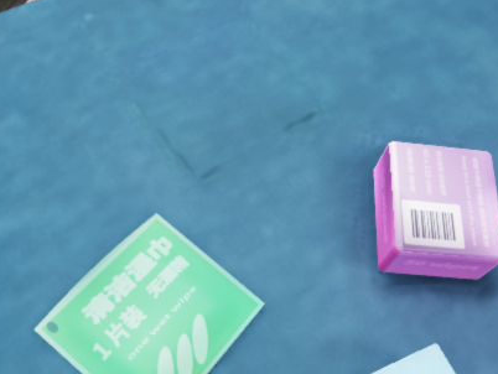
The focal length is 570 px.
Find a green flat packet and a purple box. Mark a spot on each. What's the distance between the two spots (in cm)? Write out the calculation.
Green flat packet: at (139, 328), depth ≈ 31.7 cm
Purple box: at (420, 222), depth ≈ 31.6 cm
Offset in the image plane ≈ 16.8 cm
Depth offset = 31.7 − 31.6 = 0.1 cm
Total distance = √(offset in the image plane² + depth offset²) = √(16.8² + 0.1²) = 16.8 cm
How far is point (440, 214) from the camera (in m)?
0.319
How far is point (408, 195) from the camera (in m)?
0.324
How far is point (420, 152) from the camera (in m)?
0.338
